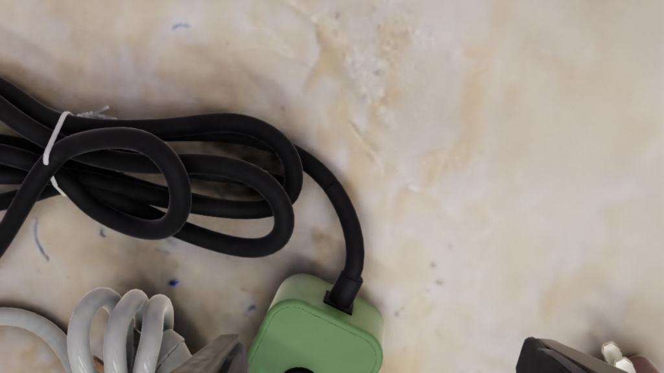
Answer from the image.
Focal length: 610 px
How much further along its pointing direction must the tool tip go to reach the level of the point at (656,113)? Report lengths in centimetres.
11.2 cm

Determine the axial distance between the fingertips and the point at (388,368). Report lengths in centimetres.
6.8 cm

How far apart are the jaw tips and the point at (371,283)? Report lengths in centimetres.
12.2 cm

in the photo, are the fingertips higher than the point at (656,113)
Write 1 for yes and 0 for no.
0

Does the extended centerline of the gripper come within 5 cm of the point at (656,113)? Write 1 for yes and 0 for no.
0

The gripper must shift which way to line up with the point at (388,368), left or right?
right

